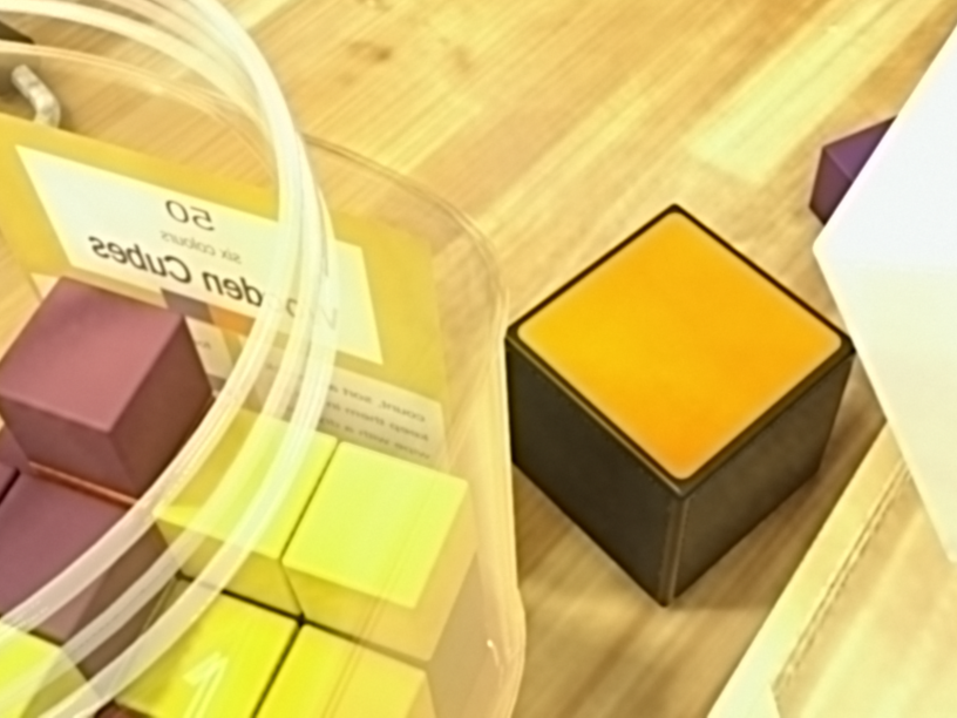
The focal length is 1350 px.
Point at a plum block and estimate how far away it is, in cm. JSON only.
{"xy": [86, 417], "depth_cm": 21.7}
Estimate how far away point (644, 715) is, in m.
0.290
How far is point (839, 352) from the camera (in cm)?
27.8
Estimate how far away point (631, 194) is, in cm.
37.8
